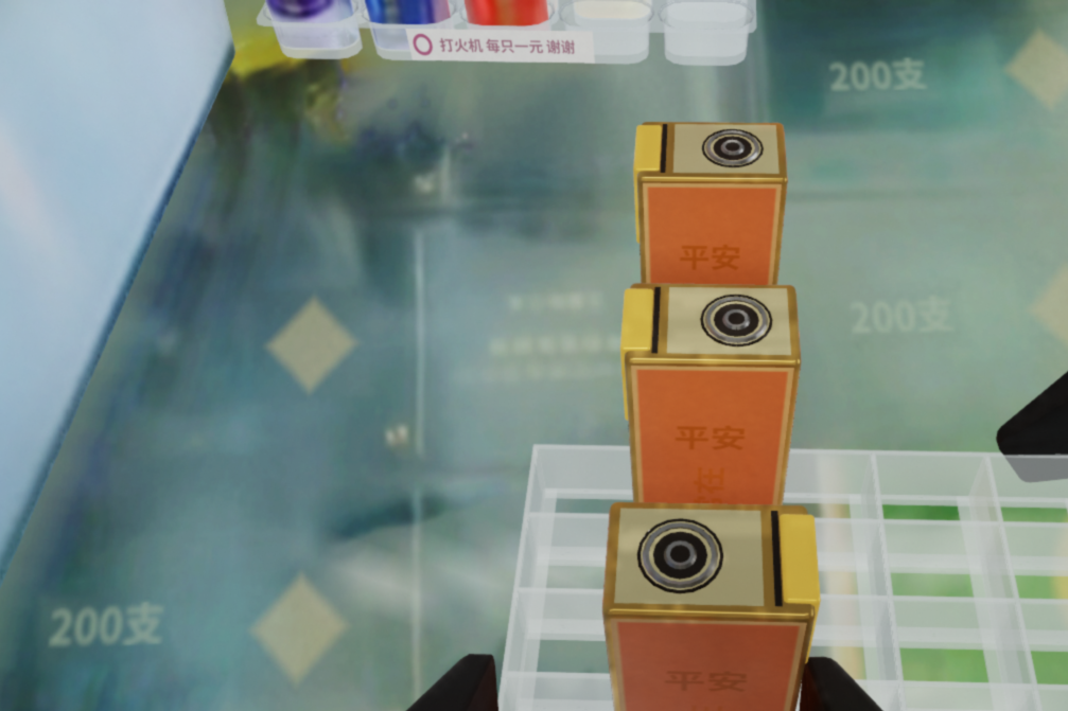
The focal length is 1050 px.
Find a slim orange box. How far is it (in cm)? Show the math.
Pixel: (681, 601)
Edge pixels: (604, 632), (814, 632)
Span in pixels = 814 − 604 = 210 px
Real span ≈ 1.7 cm
Depth = focal length × real span ÷ span in pixels = 1050 × 1.7 ÷ 210 = 8.5 cm
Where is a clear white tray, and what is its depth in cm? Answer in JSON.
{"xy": [1005, 645], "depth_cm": 16.5}
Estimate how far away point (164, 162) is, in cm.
24.3
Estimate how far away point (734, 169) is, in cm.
12.2
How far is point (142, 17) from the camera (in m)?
0.229
